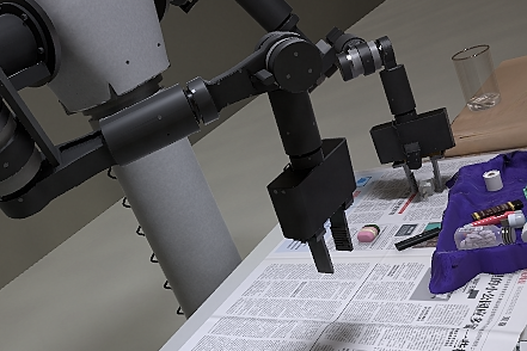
Question: What is the real-world size of the clear drinking glass at its longest?
Answer: 0.15 m

Question: Which of the two, the clear drinking glass or the black rectangular case at 411,244, is further from the camera?
Answer: the clear drinking glass

Question: Please give distance of the clear drinking glass at 486,97 from the black rectangular case at 411,244.
Answer: 0.52 m

